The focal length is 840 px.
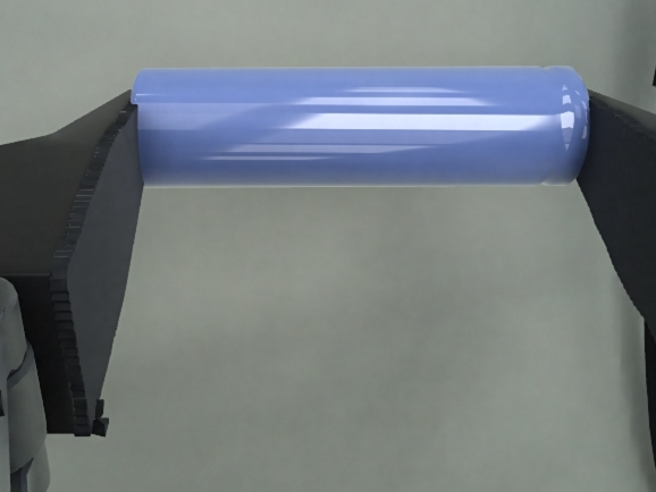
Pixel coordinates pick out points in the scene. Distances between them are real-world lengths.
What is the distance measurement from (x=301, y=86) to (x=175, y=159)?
0.021 m

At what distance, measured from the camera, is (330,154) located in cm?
11.8

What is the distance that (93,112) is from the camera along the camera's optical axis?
11.0 centimetres

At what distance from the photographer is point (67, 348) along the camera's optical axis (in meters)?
0.079

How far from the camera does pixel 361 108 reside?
0.382ft

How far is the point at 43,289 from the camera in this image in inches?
2.93

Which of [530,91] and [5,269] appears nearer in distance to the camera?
[5,269]

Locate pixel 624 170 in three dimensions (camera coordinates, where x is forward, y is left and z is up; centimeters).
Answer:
(10.9, -3.7, 1.0)

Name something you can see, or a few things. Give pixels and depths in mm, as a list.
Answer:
- blue battery [327, 119]: 116 mm

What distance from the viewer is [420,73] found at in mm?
120

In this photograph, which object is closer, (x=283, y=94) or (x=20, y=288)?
(x=20, y=288)

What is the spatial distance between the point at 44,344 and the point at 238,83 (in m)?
0.053

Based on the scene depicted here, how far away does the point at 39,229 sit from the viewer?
0.261 feet

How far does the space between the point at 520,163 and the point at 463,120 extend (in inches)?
0.42

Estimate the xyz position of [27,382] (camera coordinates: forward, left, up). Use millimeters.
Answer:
(71, 26, -12)

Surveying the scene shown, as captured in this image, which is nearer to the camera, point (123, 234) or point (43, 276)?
point (43, 276)

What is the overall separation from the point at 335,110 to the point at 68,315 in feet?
0.176

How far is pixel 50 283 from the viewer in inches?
2.92
